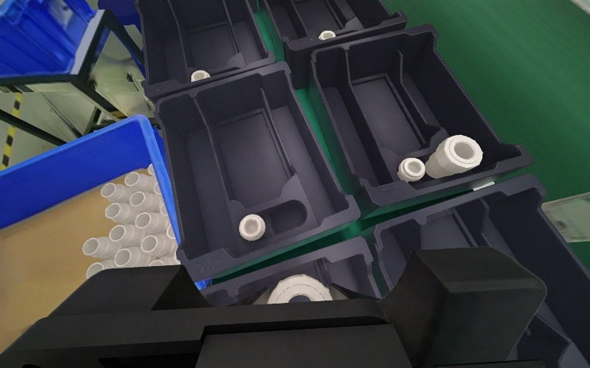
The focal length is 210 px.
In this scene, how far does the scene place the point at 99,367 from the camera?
0.032 meters

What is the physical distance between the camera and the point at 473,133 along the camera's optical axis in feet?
0.969

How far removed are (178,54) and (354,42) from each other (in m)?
0.356

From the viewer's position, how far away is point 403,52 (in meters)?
0.345

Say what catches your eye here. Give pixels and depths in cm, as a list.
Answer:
- white fitting (452, 158): 24.4 cm
- small fitting (412, 165): 27.5 cm
- black plastic tray (233, 160): 34.3 cm

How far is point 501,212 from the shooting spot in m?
0.275

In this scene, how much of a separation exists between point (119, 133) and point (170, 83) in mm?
164

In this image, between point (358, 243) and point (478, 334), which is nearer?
point (478, 334)

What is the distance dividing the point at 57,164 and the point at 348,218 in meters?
0.504

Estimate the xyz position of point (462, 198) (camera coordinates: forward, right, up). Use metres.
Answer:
(0.229, 0.183, -0.016)

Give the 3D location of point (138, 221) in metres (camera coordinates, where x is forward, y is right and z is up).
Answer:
(0.381, -0.286, -0.070)

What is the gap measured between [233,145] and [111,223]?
1.063ft

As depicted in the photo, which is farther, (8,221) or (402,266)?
(8,221)

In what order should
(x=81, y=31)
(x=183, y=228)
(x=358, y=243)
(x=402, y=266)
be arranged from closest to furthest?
(x=358, y=243) → (x=183, y=228) → (x=402, y=266) → (x=81, y=31)

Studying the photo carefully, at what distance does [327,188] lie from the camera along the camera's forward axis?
302mm

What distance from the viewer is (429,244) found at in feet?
0.936

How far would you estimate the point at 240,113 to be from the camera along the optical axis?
1.194ft

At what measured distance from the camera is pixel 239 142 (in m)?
0.354
